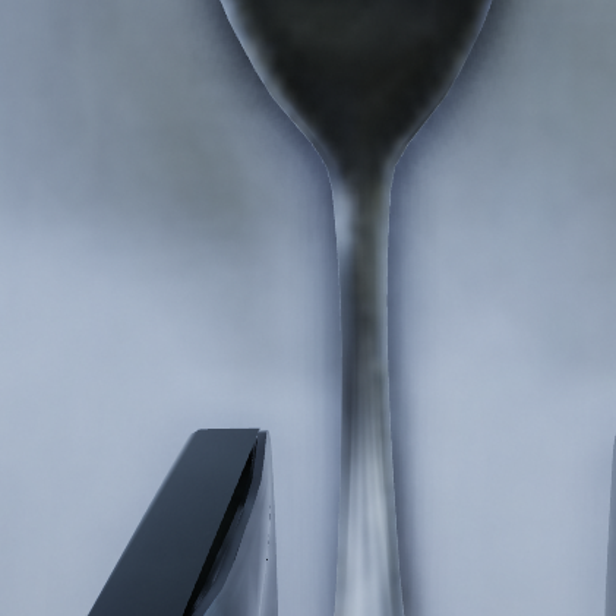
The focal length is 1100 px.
Aiming the end effector at the metal utensil located at (331, 18) requires, in the camera image, a move up.
The approach-axis offset between the TCP and the metal utensil located at (331, 18) is 21 millimetres.
Relative to the jaws and in their own frame, pixel (543, 561) is 12 millimetres to the right, 20 millimetres down and 29 millimetres forward.
The approach-axis offset between the TCP and pixel (501, 334) is 29 millimetres.
For the arm to point straight at pixel (501, 334), its up/down shift in the gripper's own frame is 9 millimetres up.
Relative to my fingers, the metal utensil located at (331, 18) is on my left.
